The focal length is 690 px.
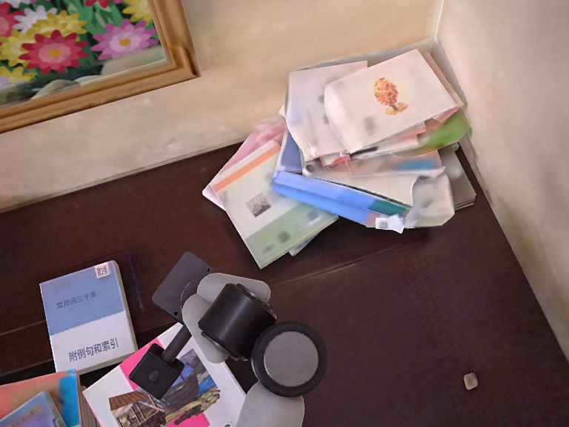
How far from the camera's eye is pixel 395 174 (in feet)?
4.19

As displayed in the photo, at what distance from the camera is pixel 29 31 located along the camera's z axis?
3.337 ft

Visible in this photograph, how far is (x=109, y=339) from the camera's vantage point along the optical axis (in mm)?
1225

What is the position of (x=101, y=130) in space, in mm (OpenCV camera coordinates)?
(-340, -154, 1287)

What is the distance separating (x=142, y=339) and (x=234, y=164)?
37.6cm

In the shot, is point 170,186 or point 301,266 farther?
point 170,186

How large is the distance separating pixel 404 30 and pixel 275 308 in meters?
0.57

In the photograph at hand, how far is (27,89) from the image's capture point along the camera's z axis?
112.1 centimetres

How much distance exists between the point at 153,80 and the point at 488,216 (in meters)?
0.67

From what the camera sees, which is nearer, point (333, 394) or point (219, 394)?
point (219, 394)

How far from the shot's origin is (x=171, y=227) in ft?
4.42

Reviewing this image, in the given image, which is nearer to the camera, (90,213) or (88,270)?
(88,270)

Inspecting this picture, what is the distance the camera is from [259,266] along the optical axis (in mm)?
1249

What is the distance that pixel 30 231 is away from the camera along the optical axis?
1.36 m

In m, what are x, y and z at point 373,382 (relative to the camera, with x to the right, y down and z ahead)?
(0.155, 0.292, 1.197)

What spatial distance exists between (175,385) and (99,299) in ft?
1.42

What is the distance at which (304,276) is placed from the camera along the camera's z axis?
1.29 m
